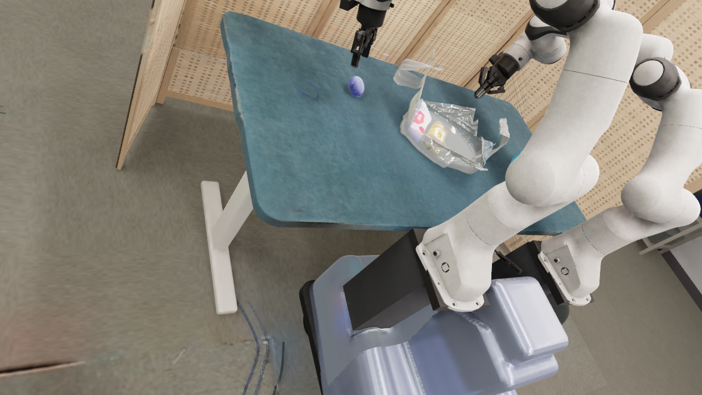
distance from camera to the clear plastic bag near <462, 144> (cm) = 145
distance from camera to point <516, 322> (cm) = 102
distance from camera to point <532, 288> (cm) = 113
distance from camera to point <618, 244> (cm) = 115
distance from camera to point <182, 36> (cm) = 159
